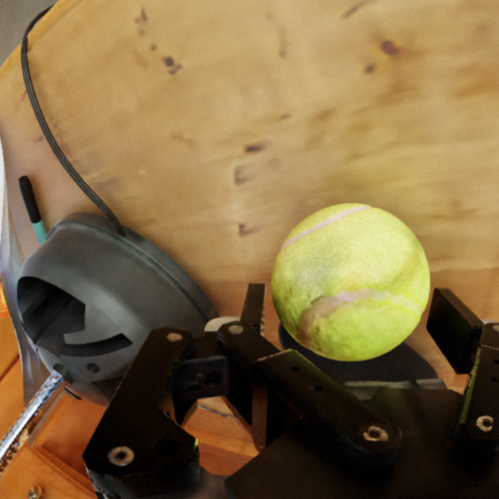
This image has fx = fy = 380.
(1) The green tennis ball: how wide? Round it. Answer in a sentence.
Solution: My estimate is 0.06 meters.
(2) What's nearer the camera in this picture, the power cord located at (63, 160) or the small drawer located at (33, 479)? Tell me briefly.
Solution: Going with the power cord.
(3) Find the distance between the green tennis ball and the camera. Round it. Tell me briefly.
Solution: Depth: 0.12 meters.
